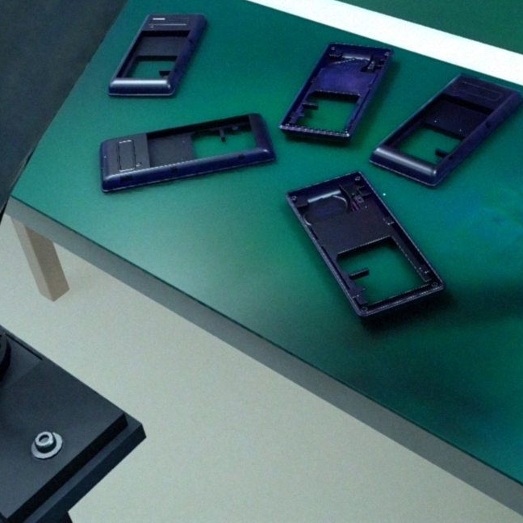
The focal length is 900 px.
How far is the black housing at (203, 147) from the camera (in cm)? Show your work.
True size ≈ 12.3 cm
Edges: (100, 167), (270, 135)
Size in pixels = √((270 − 100)² + (167 − 135)²) = 173 px
Distance from the camera = focal length × true size / size in pixels = 900 × 12.3 / 173 = 64.0 cm
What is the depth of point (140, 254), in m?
0.582
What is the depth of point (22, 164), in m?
0.384
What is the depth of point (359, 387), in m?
0.484
